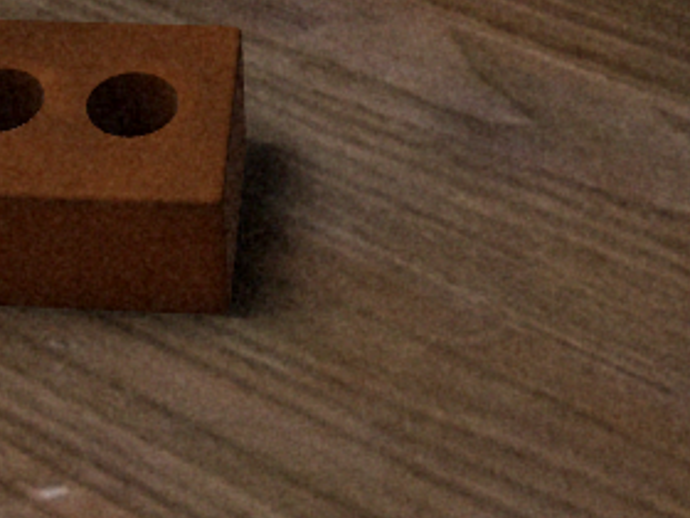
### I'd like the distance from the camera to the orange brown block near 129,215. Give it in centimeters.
about 28.7 cm

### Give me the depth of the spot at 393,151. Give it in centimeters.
about 34.5 cm

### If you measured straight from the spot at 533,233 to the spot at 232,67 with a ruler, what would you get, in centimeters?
about 7.9 cm

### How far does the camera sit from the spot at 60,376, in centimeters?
about 30.1 cm

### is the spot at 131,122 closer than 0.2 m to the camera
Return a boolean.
false

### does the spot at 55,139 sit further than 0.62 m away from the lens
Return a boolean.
false

